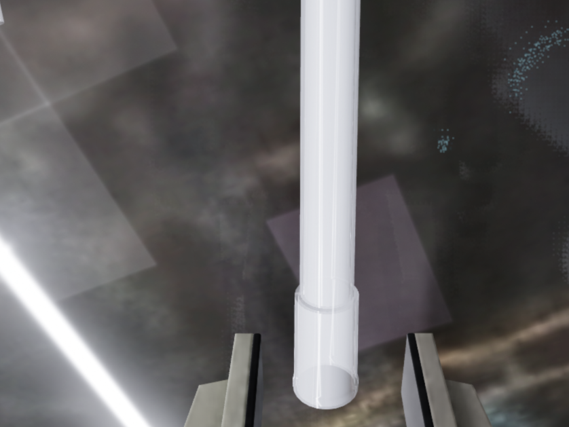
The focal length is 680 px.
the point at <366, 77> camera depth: 4.6 in.
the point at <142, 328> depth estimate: 5.8 in.
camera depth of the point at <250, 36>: 4.5 in.
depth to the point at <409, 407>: 5.1 in.
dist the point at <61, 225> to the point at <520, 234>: 3.5 in.
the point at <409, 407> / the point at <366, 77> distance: 2.5 in.
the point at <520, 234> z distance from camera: 5.2 in.
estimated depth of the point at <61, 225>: 5.3 in.
